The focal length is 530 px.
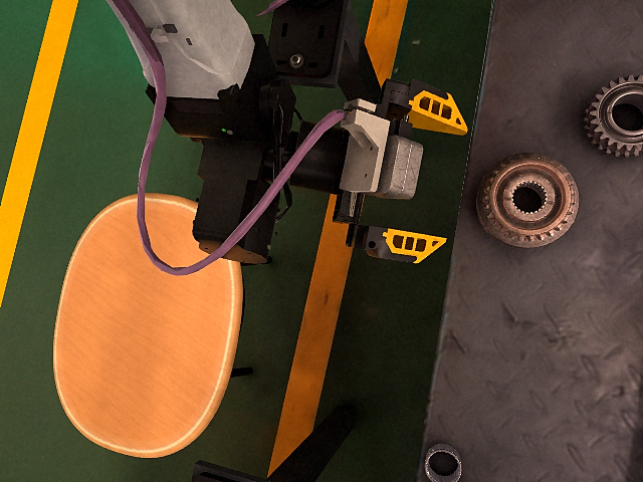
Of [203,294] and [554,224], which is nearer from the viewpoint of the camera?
[554,224]

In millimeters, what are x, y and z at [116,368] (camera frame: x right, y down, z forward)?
(-344, 213, 884)

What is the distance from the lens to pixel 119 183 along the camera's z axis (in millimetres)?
1397

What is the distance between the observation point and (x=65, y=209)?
4.689ft

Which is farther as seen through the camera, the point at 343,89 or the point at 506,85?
the point at 343,89

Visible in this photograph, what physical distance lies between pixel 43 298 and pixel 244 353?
1.946ft

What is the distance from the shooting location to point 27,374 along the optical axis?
4.624 ft

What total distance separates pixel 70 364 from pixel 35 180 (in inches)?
30.07

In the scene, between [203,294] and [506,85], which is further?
[203,294]

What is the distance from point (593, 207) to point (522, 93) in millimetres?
125

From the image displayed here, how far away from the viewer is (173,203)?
0.884 metres

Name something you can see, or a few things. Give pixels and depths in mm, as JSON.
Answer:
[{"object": "loose grey helical gear", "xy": [601, 109], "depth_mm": 461}, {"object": "synchronizer hub", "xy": [562, 188], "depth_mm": 442}, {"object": "small needle bearing cage", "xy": [450, 478], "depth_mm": 478}]

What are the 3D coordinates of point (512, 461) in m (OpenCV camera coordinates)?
(0.173, 0.200, 0.478)

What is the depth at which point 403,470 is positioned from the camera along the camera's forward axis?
3.798 ft

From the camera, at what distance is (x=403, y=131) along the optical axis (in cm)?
37.8

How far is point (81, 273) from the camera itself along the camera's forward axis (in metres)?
0.915

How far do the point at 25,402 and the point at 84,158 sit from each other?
669 mm

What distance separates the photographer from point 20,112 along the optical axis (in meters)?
1.495
